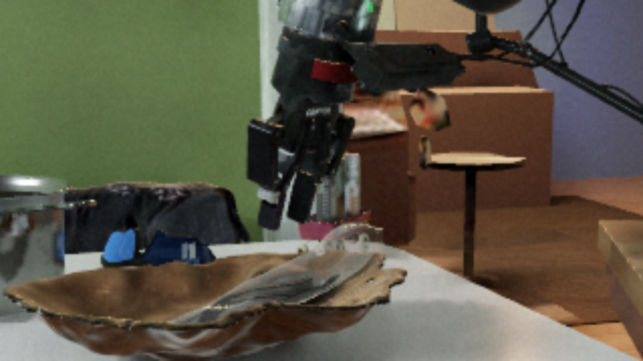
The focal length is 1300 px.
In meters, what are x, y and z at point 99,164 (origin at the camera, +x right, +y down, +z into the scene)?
(-0.338, -0.025, 1.974)

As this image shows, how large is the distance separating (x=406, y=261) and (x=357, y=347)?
359 millimetres

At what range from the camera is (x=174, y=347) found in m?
0.911

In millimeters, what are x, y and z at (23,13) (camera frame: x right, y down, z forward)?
(-441, -247, 1923)

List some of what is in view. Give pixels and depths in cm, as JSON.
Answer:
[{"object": "wooden plate", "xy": [123, 305], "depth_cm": 104.4}]

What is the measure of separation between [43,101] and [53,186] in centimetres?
77.2

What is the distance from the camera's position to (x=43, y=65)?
1938mm

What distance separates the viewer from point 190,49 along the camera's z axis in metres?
1.998

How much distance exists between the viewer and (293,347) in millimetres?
1004

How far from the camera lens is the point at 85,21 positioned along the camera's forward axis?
6.396 ft

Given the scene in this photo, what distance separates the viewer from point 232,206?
1807mm

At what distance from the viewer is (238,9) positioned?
6.609 feet

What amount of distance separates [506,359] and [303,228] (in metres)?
0.414

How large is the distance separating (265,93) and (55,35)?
0.327 meters

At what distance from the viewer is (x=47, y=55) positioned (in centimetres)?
193.8
